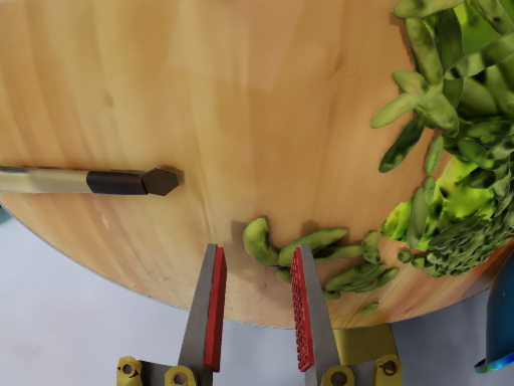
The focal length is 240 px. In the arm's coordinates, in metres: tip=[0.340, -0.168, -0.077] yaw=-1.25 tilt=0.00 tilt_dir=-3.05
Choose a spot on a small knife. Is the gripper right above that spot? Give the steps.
Small knife: pixel (121, 186)
Going straight down, the gripper lands at: (258, 228)
Offset right in the image: about -0.071 m
Offset up in the image: about 0.033 m
Image right, in the arm's axes = (cos(yaw), sin(yaw)) = (cos(-1.25), sin(-1.25)) = (0.315, -0.949)
Image up, in the arm's axes = (-sin(yaw), cos(yaw)) = (0.949, 0.315)
Move = offset right * image right + offset up * image up = -0.071 * (0.315, -0.949) + 0.033 * (0.949, 0.315) = (0.009, 0.078) m
New position = tip + move = (0.340, -0.168) + (0.009, 0.078) = (0.349, -0.090) m
Length of the move = sqrt(0.009^2 + 0.078^2) = 0.079 m
Lined up (within 0.02 m)? 0.079 >= 0.02, so no
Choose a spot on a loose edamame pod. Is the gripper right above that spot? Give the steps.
Loose edamame pod: pixel (349, 273)
Going straight down, the gripper lands at: (258, 228)
Offset right in the image: about 0.071 m
Offset up in the image: about -0.056 m
Image right, in the arm's axes = (cos(yaw), sin(yaw)) = (cos(-1.25), sin(-1.25)) = (0.315, -0.949)
Image up, in the arm's axes = (-sin(yaw), cos(yaw)) = (0.949, 0.315)
Move = offset right * image right + offset up * image up = 0.071 * (0.315, -0.949) + (-0.056) * (0.949, 0.315) = (-0.031, -0.085) m
New position = tip + move = (0.340, -0.168) + (-0.031, -0.085) = (0.309, -0.253) m
Length of the move = sqrt((-0.031)^2 + (-0.085)^2) = 0.090 m
Lined up (within 0.02 m)? 0.090 >= 0.02, so no
